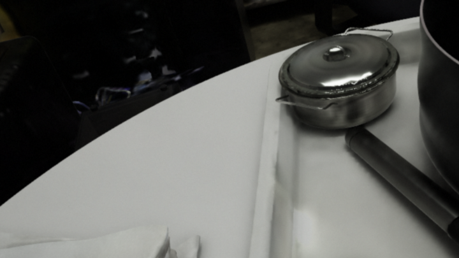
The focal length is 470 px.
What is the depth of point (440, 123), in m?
0.260
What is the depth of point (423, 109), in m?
0.283
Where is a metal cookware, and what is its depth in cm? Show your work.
Pixel: (325, 74)
Edge pixels: (282, 75), (396, 52)
Size in the image = √((396 − 282)² + (75 − 52)²) = 116 px
Physical size ≈ 9.1 cm
Distance = focal length × physical size ÷ size in the image = 470 × 9.1 ÷ 116 = 36.9 cm
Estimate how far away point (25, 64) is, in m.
0.954
